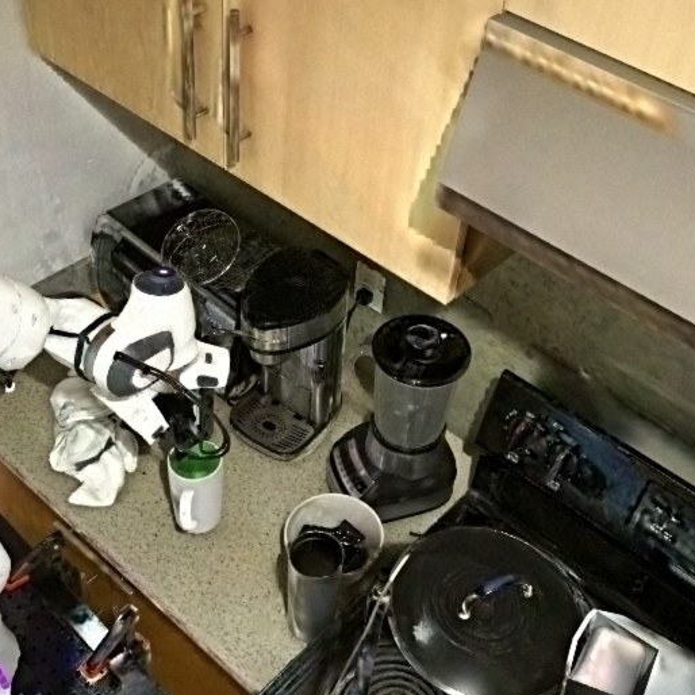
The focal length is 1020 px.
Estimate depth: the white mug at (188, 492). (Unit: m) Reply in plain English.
Its depth is about 1.57 metres.
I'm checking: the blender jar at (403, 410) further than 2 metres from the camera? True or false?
False
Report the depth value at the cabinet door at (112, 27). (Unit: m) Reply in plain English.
It's 1.46 metres away.
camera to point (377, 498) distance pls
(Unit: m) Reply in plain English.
Looks like 1.69 metres.
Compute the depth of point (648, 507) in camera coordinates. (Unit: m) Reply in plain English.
It's 1.46 metres away.
